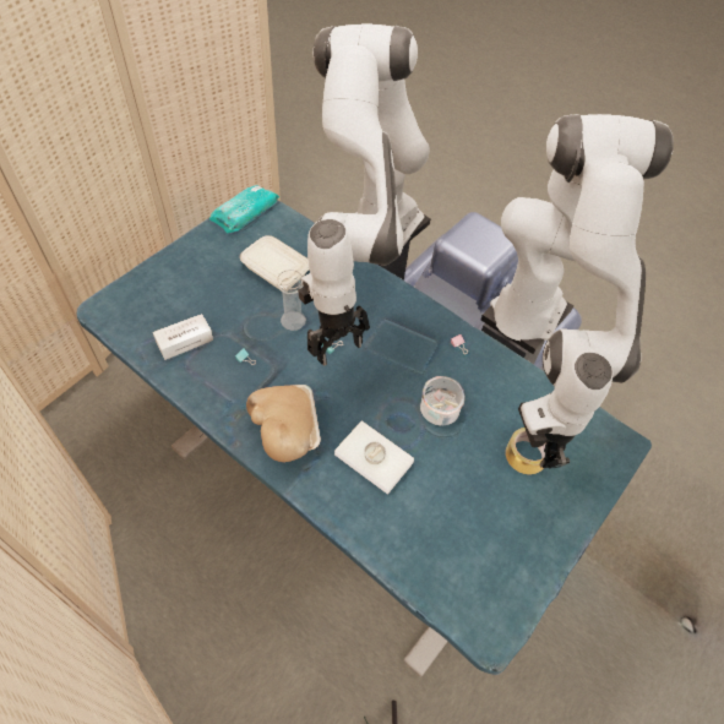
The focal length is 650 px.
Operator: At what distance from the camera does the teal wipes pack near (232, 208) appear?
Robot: around 6.3 ft
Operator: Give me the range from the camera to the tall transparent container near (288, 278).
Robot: around 5.4 ft
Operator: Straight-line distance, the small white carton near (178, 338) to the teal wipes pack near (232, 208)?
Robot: around 1.6 ft
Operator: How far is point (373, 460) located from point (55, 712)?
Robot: around 2.8 ft
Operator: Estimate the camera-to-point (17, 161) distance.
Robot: around 5.7 ft
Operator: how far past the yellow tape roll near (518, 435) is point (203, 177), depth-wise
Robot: around 2.8 ft
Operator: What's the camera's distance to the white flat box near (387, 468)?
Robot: around 4.9 ft
